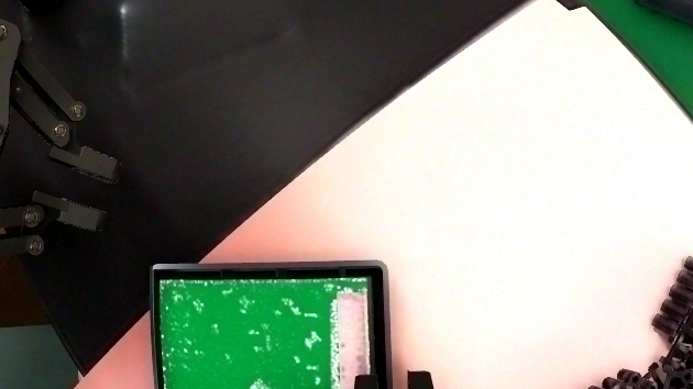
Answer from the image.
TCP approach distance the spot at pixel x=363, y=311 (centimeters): 2.6
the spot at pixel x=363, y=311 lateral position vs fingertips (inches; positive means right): -0.4
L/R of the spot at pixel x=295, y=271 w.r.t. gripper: left
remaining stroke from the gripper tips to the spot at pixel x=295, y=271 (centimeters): 5.3
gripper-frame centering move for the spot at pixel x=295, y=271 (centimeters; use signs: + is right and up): -4.4, 2.4
